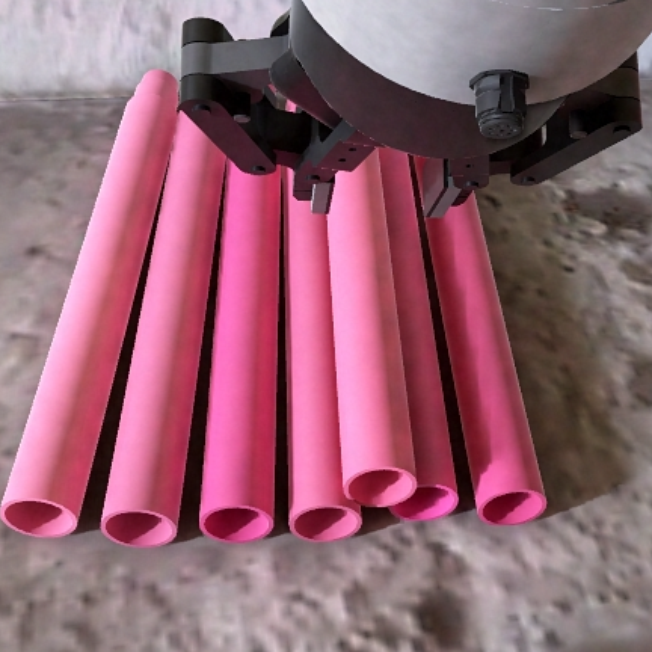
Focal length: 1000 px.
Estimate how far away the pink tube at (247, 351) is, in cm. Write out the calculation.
Actual size ≈ 2.4 cm
Edges: (212, 349), (277, 354)
Size in pixels = √((277 - 212)² + (354 - 349)²) = 65 px
Distance from the camera = focal length · actual size / size in pixels = 1000 · 2.4 / 65 = 36.9 cm
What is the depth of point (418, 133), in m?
0.233
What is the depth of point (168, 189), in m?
0.433
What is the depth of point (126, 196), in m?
0.420
